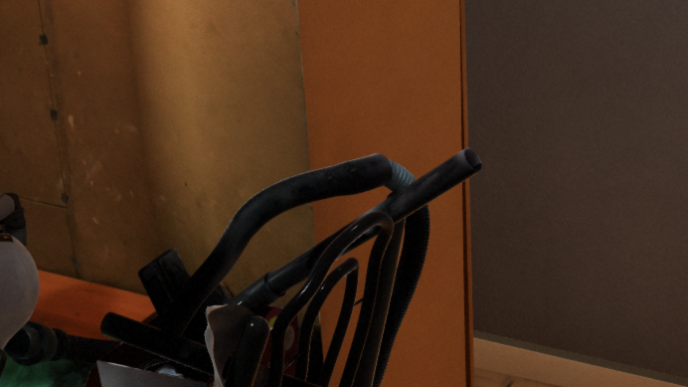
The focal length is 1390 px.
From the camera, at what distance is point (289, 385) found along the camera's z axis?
164.7 centimetres

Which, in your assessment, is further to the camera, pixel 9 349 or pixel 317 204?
pixel 317 204

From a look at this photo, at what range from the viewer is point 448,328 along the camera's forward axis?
2405 mm

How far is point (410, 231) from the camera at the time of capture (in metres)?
1.837

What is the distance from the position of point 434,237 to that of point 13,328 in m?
1.045

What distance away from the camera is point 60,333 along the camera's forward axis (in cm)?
181.2

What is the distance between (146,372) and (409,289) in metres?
0.375

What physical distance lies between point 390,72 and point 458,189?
37.7 centimetres

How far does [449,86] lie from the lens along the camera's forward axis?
7.398ft

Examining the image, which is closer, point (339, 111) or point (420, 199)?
point (420, 199)

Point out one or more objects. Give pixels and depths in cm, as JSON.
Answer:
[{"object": "chair", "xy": [381, 268], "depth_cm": 181.6}, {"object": "vacuum hose", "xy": [192, 294], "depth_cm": 170.8}]

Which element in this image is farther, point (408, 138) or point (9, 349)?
point (408, 138)

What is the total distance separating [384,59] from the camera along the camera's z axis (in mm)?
2021

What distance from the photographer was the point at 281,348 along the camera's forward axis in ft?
5.223

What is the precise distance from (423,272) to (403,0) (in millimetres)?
465

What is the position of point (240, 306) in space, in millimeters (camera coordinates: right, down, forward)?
(-115, 125, 1536)

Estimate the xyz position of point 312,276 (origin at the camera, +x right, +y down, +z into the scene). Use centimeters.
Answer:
(-3.6, 9.4, 157.7)

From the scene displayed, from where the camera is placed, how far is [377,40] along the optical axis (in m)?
1.992
